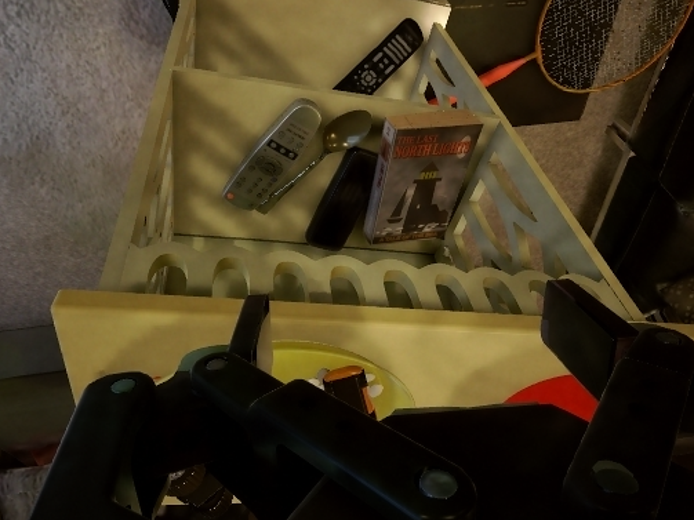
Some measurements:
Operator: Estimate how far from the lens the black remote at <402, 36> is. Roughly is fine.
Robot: That's 81 centimetres.
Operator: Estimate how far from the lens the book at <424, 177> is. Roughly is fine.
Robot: That's 60 centimetres.
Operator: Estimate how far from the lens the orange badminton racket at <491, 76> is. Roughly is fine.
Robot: That's 98 centimetres.
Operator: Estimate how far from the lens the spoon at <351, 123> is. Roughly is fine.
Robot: That's 58 centimetres.
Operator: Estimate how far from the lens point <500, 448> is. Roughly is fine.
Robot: That's 9 centimetres.
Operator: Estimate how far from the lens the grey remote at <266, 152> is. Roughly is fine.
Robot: That's 57 centimetres.
